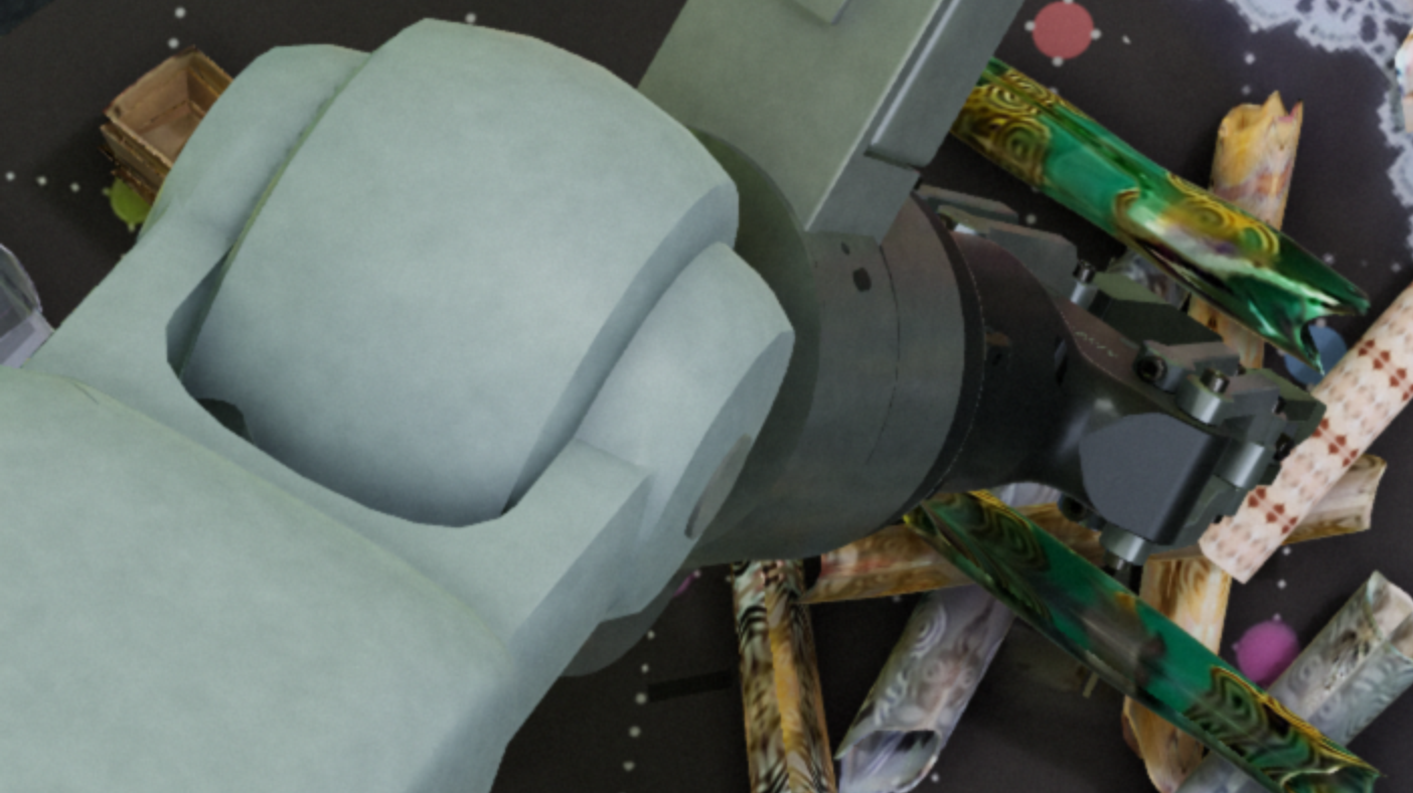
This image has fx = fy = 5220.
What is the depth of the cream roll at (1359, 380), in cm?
112.3
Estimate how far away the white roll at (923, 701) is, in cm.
114.7
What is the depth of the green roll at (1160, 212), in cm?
114.0
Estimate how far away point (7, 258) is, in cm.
110.9
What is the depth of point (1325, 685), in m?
1.12
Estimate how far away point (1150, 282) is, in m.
1.16
